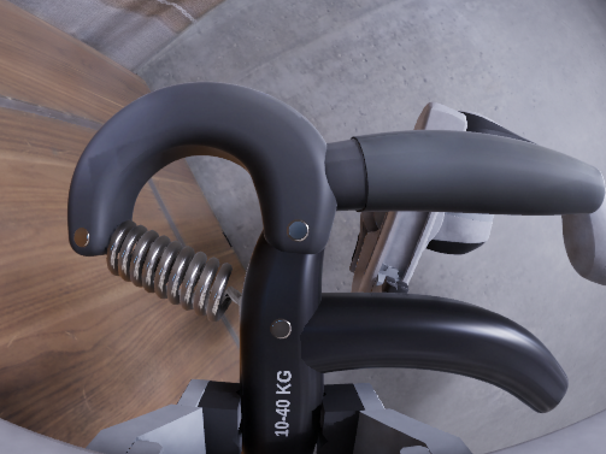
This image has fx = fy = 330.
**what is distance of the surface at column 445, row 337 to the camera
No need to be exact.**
7 cm.

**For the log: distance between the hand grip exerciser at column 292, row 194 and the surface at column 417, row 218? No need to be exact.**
22 cm.

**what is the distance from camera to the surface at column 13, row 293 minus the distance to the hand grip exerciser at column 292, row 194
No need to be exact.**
12 cm.

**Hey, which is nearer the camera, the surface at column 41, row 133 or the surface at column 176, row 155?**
The surface at column 176, row 155.

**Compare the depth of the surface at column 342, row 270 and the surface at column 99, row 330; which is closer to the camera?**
The surface at column 99, row 330.

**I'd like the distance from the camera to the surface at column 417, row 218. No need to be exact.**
26 cm.

